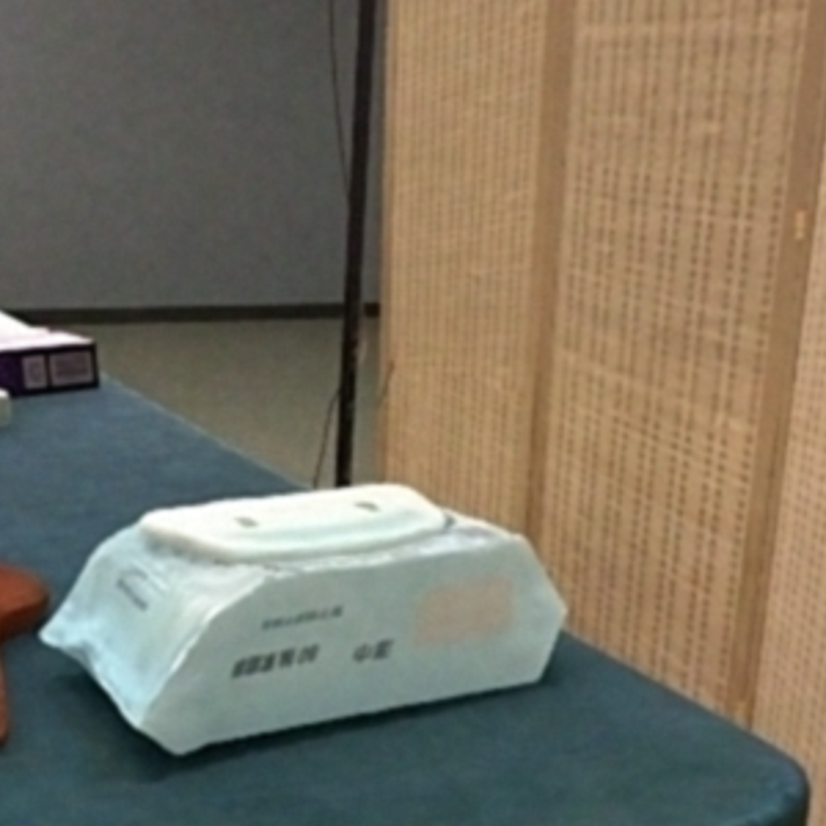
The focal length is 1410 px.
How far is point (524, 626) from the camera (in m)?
0.567
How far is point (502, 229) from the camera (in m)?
1.791
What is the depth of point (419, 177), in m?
2.004
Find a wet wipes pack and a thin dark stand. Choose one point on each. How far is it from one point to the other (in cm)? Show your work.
Wet wipes pack: at (249, 629), depth ≈ 49.3 cm
Thin dark stand: at (362, 108), depth ≈ 178.5 cm
Offset in the image plane ≈ 56.5 cm
Depth offset = 178.5 − 49.3 = 129.2 cm
Straight-line distance = √(offset in the image plane² + depth offset²) = √(56.5² + 129.2²) = 141.0 cm
